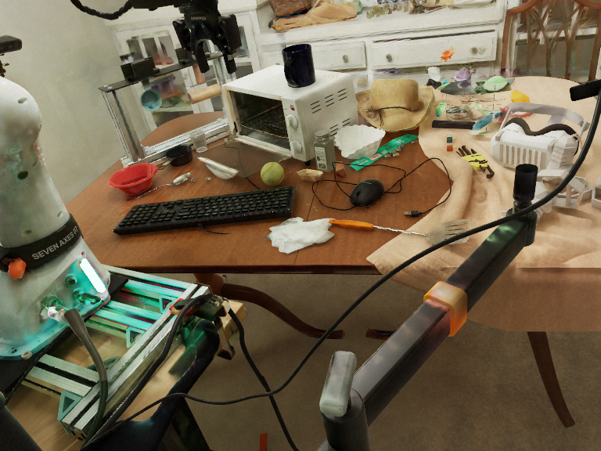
measured depth of the surface at x=486, y=157: 109 cm
depth at the white crumpled cloth at pixel x=289, y=232: 99 cm
more distant of the surface at x=530, y=310 / the white fluted paper filter at pixel x=368, y=142: the white fluted paper filter at pixel x=368, y=142
